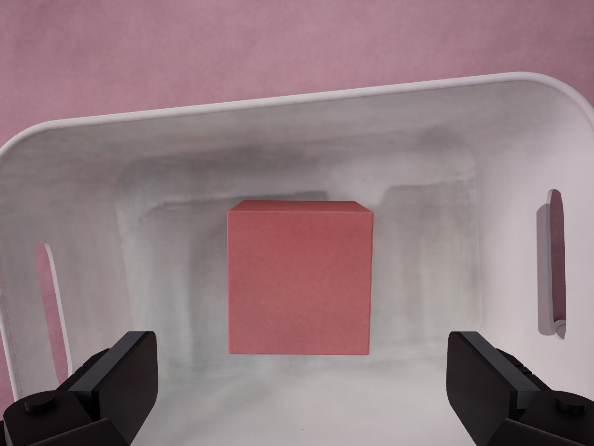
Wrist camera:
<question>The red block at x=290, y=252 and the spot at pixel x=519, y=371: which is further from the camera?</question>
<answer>The red block at x=290, y=252.</answer>
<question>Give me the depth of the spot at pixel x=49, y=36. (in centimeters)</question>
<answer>26.9 centimeters.</answer>
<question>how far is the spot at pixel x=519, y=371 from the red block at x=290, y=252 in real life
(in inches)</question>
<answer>5.1 inches.</answer>
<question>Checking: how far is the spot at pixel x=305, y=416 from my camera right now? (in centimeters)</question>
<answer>24.0 centimeters.</answer>
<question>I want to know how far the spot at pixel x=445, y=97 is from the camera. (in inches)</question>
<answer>7.3 inches.</answer>
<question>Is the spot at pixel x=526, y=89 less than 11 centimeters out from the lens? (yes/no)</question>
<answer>No.</answer>
